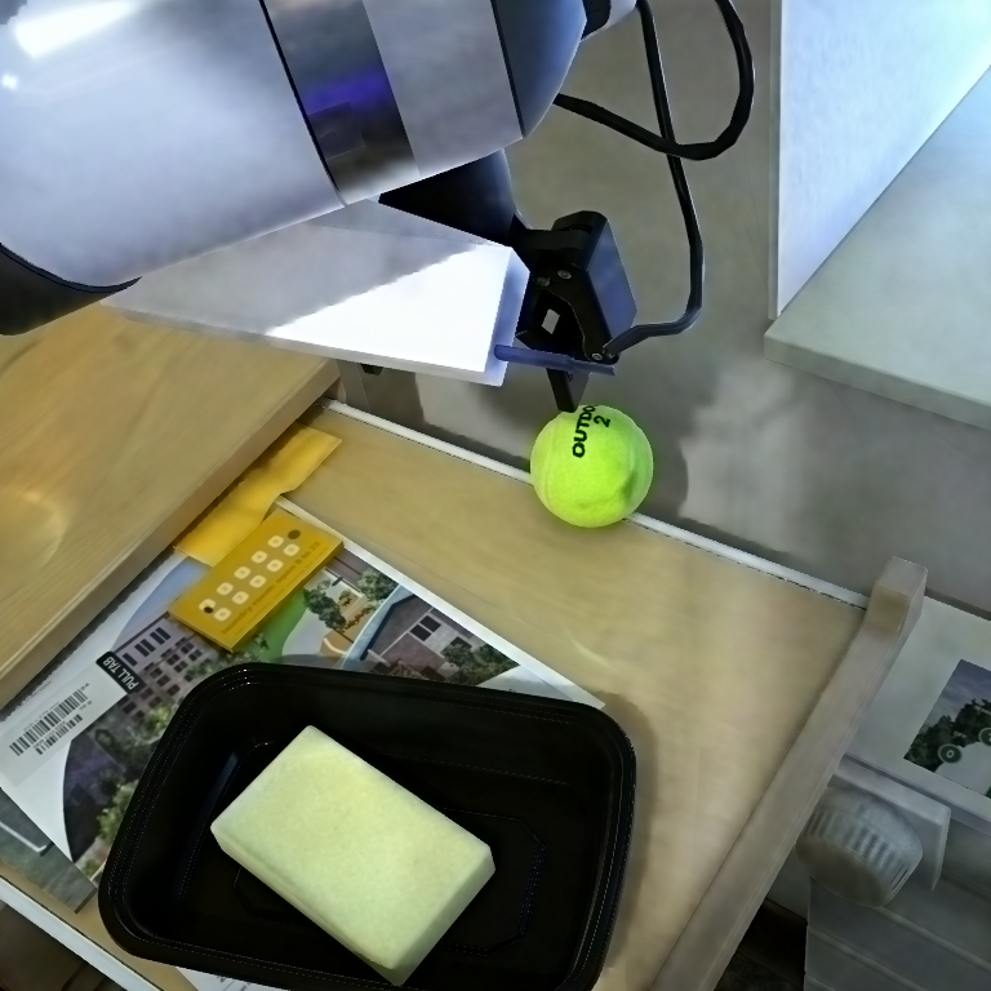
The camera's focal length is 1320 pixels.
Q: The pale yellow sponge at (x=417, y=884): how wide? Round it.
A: ~7 cm
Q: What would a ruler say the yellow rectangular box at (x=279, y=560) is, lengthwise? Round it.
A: ~9 cm
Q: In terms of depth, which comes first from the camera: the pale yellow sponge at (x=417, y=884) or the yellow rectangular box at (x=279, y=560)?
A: the pale yellow sponge
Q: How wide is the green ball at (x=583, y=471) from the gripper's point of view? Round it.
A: ~7 cm
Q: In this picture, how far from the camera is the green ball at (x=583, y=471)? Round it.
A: ~69 cm
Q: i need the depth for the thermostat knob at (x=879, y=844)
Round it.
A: ~69 cm
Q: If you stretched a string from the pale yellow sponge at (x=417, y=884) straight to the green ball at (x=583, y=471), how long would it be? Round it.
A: ~23 cm
